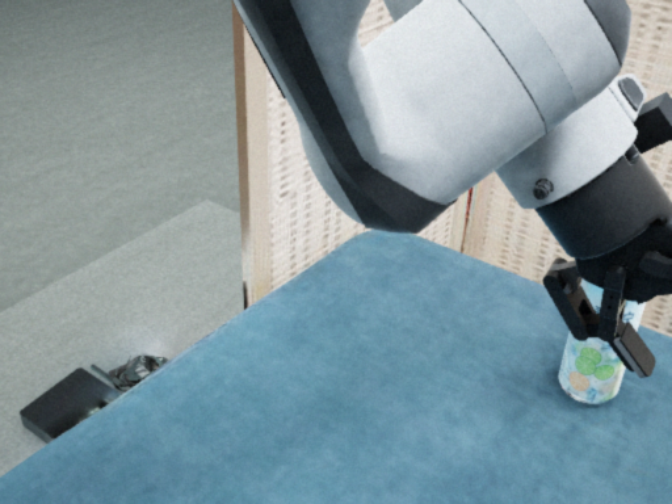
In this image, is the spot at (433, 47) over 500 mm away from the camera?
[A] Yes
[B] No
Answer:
[B]
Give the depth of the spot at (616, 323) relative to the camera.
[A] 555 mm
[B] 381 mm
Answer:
[A]
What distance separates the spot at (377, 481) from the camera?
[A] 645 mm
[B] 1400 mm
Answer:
[A]
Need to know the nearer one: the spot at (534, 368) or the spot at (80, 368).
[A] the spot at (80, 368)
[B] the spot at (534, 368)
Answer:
[B]
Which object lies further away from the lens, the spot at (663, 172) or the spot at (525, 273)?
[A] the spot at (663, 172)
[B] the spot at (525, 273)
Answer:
[B]
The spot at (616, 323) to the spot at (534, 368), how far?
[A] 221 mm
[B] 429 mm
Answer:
[A]
